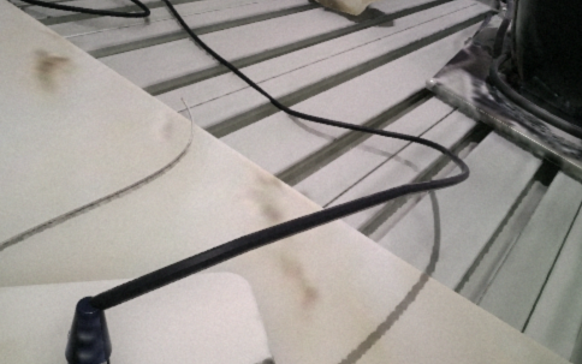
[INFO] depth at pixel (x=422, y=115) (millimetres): 318
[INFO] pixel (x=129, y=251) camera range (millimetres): 172
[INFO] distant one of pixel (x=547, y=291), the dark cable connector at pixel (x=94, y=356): pixel (x=547, y=291)
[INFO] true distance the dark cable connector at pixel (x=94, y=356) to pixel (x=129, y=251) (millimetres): 86
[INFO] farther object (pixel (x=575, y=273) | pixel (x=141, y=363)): pixel (x=575, y=273)
